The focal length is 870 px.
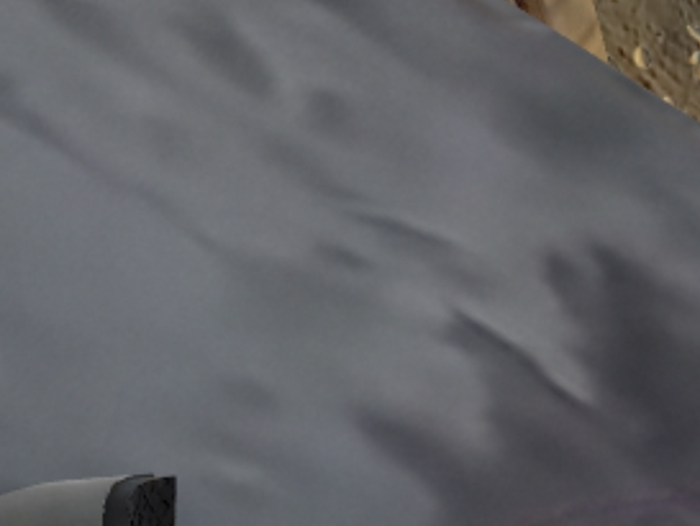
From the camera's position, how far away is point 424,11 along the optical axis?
0.710 ft

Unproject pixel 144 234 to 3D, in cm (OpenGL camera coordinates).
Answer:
(-4.9, 0.7, -21.2)

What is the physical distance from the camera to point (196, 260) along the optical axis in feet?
0.689

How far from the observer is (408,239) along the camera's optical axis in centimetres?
20.7

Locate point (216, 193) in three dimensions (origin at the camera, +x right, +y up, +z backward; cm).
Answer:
(-3.2, 1.7, -21.2)

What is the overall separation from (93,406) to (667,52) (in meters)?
0.934

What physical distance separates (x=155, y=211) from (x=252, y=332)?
3.8 centimetres

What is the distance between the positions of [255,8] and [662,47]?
0.882 m

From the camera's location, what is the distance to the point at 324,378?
20.3 cm

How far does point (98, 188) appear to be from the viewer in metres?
0.215

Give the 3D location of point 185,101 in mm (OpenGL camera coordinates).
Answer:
(-40, 40, -217)

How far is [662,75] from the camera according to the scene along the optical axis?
98.7cm

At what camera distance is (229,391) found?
0.204 metres

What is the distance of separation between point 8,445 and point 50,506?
0.422 feet

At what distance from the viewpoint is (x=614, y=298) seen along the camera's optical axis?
202 millimetres

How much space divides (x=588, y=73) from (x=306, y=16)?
0.233 ft

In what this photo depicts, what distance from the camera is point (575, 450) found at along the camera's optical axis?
7.75 inches

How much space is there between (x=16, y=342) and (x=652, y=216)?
15.4cm
